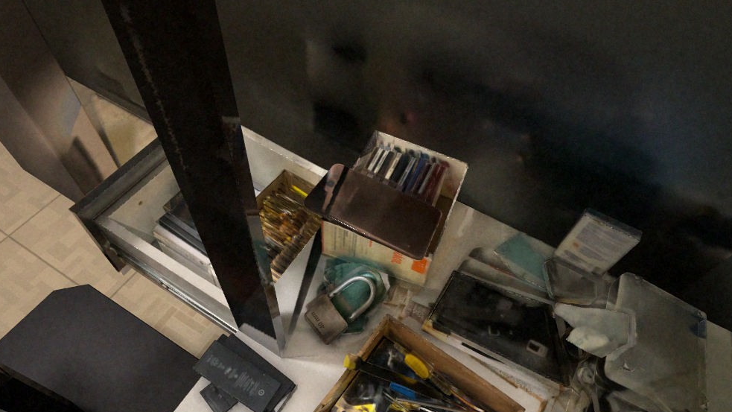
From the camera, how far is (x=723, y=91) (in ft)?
2.490

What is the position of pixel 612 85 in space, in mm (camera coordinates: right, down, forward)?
(434, -213, 845)

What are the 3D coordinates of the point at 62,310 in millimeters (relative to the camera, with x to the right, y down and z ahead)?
(-792, 272, 1233)

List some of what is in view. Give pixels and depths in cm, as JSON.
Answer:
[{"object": "dark brown phone", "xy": [357, 194], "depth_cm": 56.6}, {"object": "yellow capped screwdriver", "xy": [412, 384], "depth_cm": 48.1}, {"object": "green cloth", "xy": [351, 294], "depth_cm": 56.7}, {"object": "battery", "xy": [234, 340], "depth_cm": 53.2}]

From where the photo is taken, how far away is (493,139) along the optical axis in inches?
42.20

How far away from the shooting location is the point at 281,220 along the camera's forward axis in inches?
30.97

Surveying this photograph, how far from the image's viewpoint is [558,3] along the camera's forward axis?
796mm

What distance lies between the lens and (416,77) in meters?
1.062

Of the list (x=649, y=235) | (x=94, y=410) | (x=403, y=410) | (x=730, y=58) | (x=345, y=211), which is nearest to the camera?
(x=403, y=410)

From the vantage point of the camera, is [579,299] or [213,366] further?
[579,299]

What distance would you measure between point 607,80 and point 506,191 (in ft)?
1.238

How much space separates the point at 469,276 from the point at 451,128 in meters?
0.599

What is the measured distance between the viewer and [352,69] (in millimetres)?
1147

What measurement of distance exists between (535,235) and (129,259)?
0.935m

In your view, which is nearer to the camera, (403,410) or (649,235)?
(403,410)

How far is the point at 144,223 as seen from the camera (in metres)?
0.787

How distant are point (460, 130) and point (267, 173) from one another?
476mm

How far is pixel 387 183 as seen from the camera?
1.947 feet
